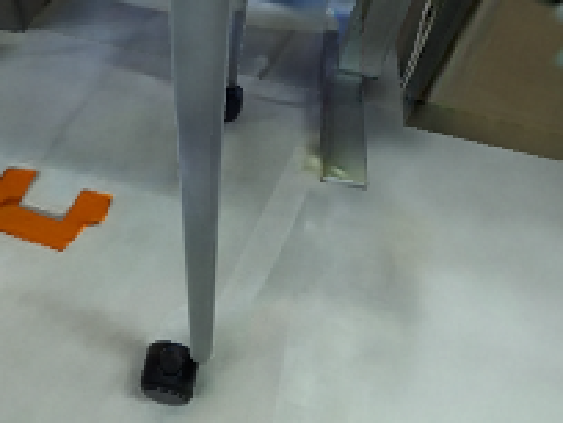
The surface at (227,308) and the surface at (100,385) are 0.160 m apart.
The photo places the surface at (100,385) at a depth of 0.425 m.
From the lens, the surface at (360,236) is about 0.636 m away.
